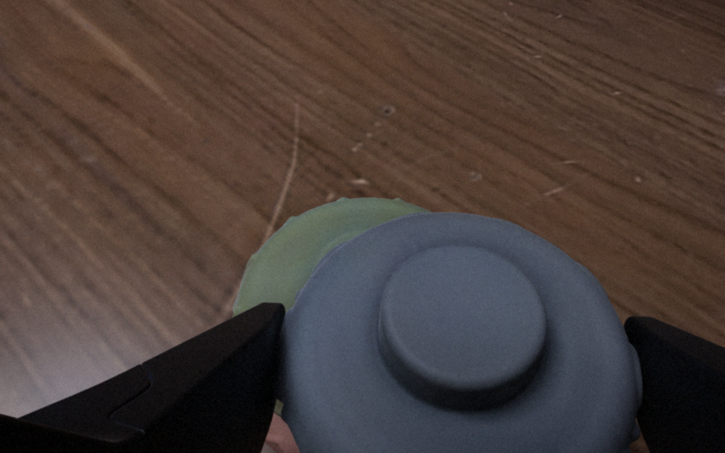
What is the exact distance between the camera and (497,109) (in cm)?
23.1

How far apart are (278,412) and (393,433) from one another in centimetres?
5.1

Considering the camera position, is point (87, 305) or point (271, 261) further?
point (87, 305)

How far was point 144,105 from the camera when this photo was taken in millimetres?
237

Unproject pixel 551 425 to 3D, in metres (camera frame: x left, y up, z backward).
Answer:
(-0.028, -0.030, -0.089)

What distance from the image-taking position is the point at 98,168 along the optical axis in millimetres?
217

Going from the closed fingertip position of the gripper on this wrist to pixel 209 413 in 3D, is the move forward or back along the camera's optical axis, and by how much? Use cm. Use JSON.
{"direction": "back", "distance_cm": 3.6}

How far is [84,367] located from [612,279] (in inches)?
6.23

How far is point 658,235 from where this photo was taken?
19.4 cm

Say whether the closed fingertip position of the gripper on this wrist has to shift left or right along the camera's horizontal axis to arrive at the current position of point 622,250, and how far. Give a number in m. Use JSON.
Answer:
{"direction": "right", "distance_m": 0.068}

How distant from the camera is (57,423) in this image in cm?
6.2

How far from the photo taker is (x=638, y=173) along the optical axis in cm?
21.0

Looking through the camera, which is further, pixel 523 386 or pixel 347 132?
pixel 347 132

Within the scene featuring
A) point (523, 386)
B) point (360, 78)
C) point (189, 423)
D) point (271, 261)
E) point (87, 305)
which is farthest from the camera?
point (360, 78)

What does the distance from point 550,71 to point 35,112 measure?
206mm

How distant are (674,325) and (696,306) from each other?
10 mm

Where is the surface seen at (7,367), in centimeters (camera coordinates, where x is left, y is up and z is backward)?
(10.1, -4.0, -17.1)

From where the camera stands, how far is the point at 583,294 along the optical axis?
10.3cm

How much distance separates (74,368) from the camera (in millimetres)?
171

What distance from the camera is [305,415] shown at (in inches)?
3.66

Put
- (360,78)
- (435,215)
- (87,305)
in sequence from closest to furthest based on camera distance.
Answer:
(435,215)
(87,305)
(360,78)

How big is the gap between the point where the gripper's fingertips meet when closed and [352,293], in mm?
20

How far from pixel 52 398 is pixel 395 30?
19.3 centimetres

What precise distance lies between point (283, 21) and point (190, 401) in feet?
0.749

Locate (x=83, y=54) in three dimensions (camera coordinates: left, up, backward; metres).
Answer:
(0.120, 0.074, -0.258)

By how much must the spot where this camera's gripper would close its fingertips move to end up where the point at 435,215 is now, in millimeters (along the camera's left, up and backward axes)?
(0, 23, -4)

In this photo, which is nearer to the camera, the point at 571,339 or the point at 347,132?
the point at 571,339
